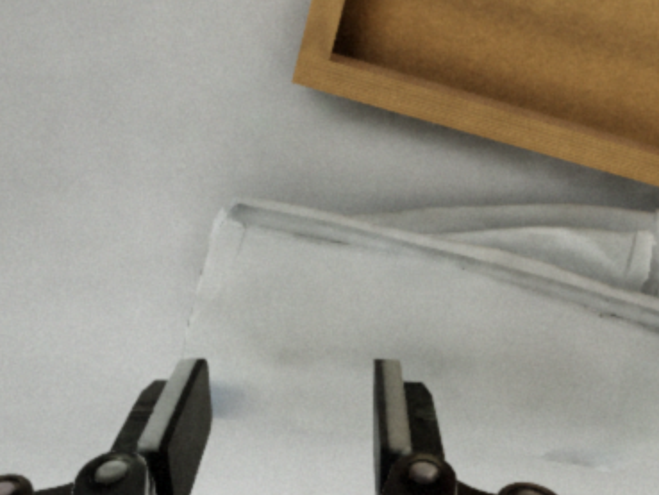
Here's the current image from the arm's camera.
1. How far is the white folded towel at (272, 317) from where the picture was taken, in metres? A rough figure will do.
0.18 m.
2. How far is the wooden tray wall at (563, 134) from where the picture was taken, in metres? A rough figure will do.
0.16 m.
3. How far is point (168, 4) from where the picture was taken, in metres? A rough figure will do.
0.18 m.
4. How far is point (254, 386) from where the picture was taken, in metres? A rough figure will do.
0.20 m.
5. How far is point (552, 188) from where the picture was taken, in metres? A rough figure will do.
0.20 m.
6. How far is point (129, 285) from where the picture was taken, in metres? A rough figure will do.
0.22 m.
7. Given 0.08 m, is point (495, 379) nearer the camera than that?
No.
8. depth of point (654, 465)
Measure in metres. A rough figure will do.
0.24 m.
